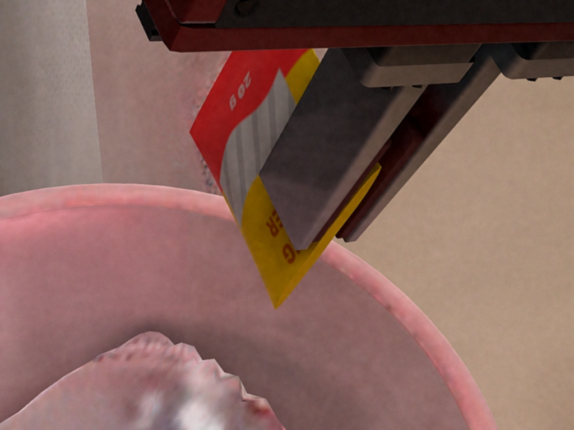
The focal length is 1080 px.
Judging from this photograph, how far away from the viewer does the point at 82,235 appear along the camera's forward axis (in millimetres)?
427

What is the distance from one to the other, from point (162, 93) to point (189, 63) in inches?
0.75

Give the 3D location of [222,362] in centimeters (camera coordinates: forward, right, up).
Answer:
(47.2, -2.8, -6.5)

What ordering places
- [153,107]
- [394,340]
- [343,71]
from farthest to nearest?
[153,107]
[394,340]
[343,71]

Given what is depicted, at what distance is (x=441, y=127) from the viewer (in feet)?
0.81

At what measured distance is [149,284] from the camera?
1.469ft

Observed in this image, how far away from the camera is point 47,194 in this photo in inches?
16.29

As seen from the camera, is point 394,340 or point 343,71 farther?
point 394,340

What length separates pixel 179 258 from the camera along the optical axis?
17.18 inches

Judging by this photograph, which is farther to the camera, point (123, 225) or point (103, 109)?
point (103, 109)

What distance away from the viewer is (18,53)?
521 mm

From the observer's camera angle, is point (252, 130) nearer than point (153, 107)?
Yes

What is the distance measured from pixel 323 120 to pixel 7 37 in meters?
0.31

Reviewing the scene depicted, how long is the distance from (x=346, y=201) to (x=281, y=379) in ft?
0.70

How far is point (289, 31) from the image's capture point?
6.94 inches

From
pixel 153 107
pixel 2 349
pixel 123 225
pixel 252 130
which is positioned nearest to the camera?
pixel 252 130

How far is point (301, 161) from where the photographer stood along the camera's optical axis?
26.3cm

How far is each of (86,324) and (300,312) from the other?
0.10 metres

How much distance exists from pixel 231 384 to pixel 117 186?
91mm

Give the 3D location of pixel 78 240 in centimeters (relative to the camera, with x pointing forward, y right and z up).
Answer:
(42.8, -8.3, -1.0)

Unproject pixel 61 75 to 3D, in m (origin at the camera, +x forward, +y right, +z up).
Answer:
(0.509, -0.106, 0.066)

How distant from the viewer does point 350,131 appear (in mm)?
243

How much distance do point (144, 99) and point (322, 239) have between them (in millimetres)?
253
